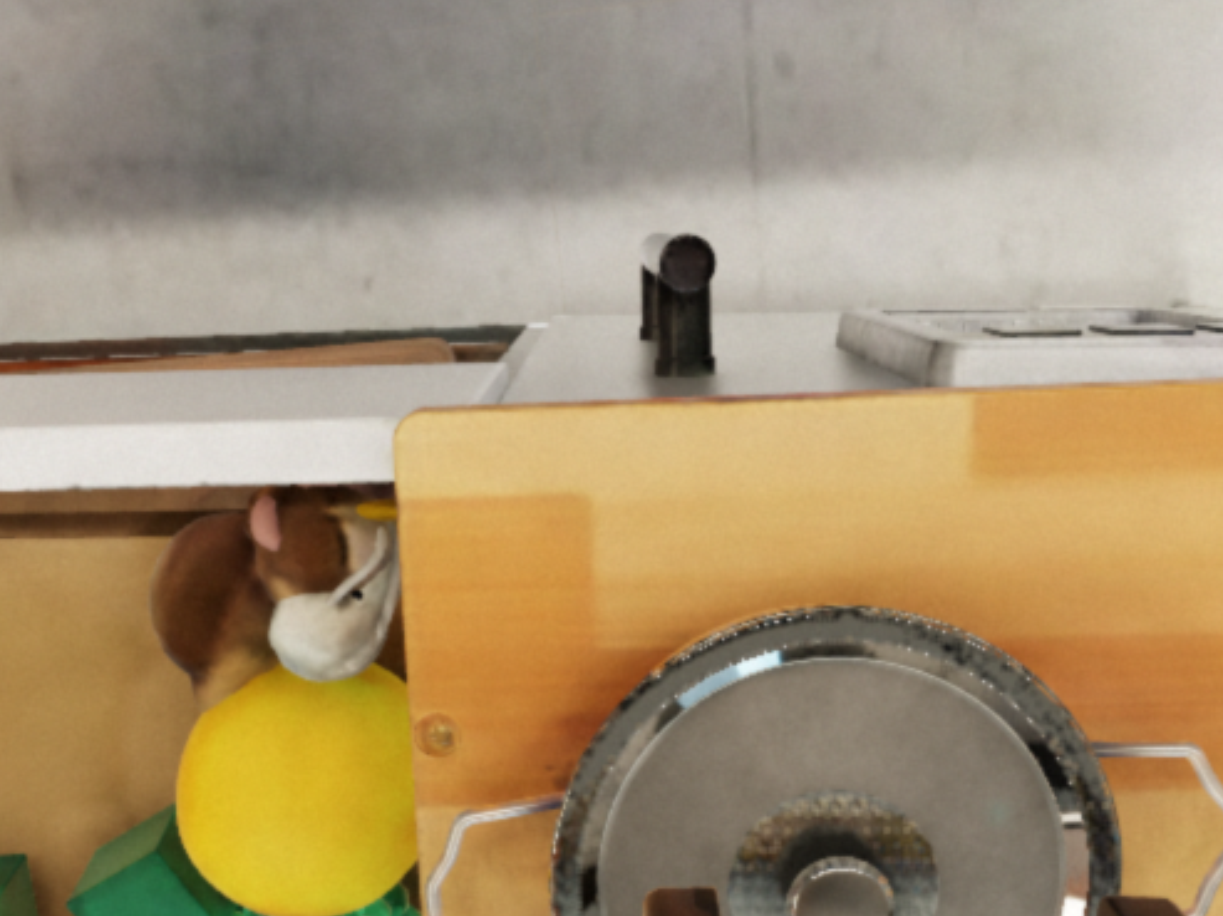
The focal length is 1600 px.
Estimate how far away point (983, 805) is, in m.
0.276
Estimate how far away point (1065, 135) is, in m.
0.821
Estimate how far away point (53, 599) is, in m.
0.395
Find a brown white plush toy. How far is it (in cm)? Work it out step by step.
Position in the image: (331, 594)
Opposite edges: (257, 491), (300, 677)
Size in the image = √((300 − 257)² + (677 − 491)²) = 191 px
True size ≈ 4.1 cm
Distance = focal length × true size ÷ size in the image = 1600 × 4.1 ÷ 191 = 34.3 cm
